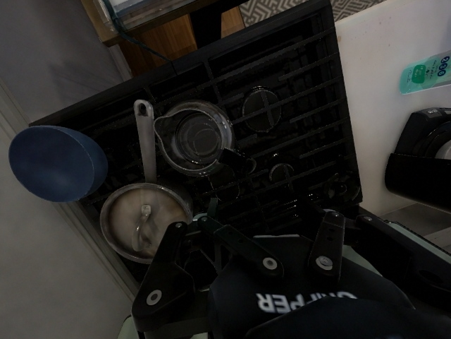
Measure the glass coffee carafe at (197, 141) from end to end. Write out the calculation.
Physical size: about 13.1 cm
Opposite edges: (175, 104), (216, 171)
Size in pixels = sqrt((216 - 175)^2 + (171 - 104)^2) = 79 px
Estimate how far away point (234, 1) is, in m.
0.468
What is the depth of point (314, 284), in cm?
6.0
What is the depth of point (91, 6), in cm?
35.7
